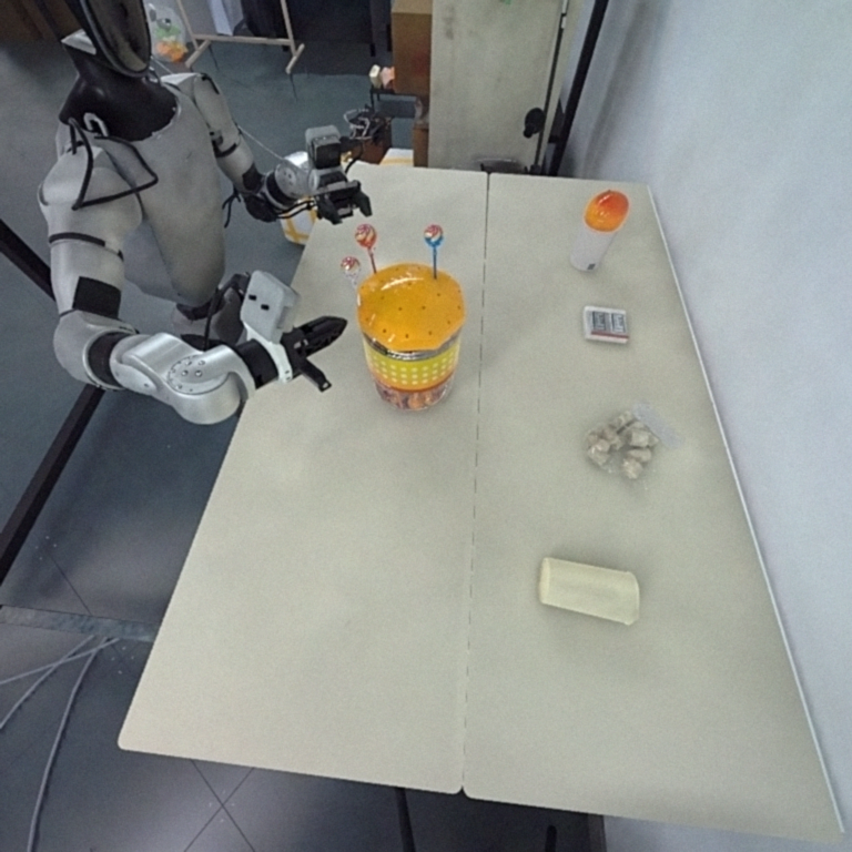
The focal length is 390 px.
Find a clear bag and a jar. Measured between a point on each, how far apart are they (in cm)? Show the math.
Clear bag: at (621, 449), depth ≈ 59.5 cm
Jar: at (399, 371), depth ≈ 54.7 cm
Difference across the image ≈ 35.5 cm
Depth difference = 59.5 - 54.7 = 4.8 cm
Distance = sqrt(difference across the image^2 + depth difference^2) = sqrt(35.5^2 + 4.8^2) = 35.8 cm
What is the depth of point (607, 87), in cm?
141.2
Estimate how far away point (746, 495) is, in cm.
61.4
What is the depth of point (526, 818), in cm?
101.5
